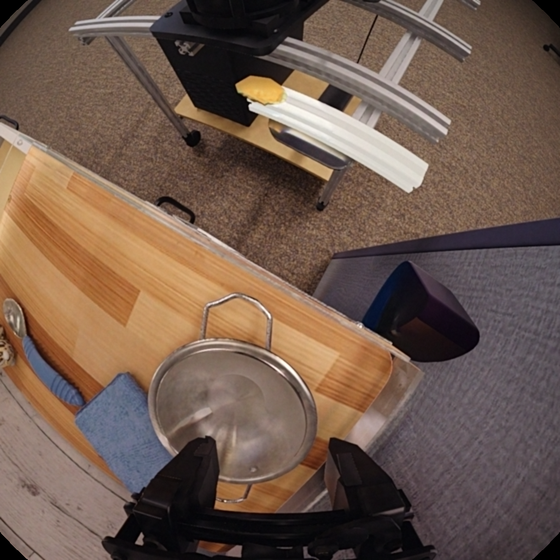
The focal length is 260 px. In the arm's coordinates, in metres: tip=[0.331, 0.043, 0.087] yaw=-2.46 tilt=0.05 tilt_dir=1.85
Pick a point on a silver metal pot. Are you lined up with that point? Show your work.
Silver metal pot: pixel (200, 387)
Where the gripper would land: (275, 408)
Offset right in the picture ≈ -0.049 m
Offset up in the picture ≈ 0.013 m
Picture right, in the arm's axes = (cos(yaw), sin(yaw)) = (cos(-2.46), sin(-2.46)) = (-0.777, -0.630)
Picture up, in the arm's axes = (-sin(yaw), cos(yaw)) = (0.630, -0.777)
Move = offset right * picture right + offset up * picture up = -0.049 * (-0.777, -0.630) + 0.013 * (0.630, -0.777) = (0.046, 0.021) m
New position = tip + move = (0.331, 0.043) + (0.046, 0.021) = (0.377, 0.064) m
Length of the move = sqrt(0.046^2 + 0.021^2) = 0.051 m
Lined up (within 0.02 m)? 0.051 >= 0.02, so no
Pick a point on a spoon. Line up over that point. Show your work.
Spoon: pixel (53, 384)
Where the gripper would land: (275, 408)
Offset right in the picture ≈ -0.183 m
Offset up in the picture ≈ -0.003 m
Picture right, in the arm's axes = (cos(yaw), sin(yaw)) = (cos(-2.46), sin(-2.46)) = (-0.777, -0.630)
Picture up, in the arm's axes = (-sin(yaw), cos(yaw)) = (0.630, -0.777)
Move = offset right * picture right + offset up * picture up = -0.183 * (-0.777, -0.630) + (-0.003) * (0.630, -0.777) = (0.140, 0.118) m
New position = tip + move = (0.331, 0.043) + (0.140, 0.118) = (0.471, 0.161) m
Length of the move = sqrt(0.140^2 + 0.118^2) = 0.183 m
Lined up before the move (within 0.02 m)? 0.183 >= 0.02, so no
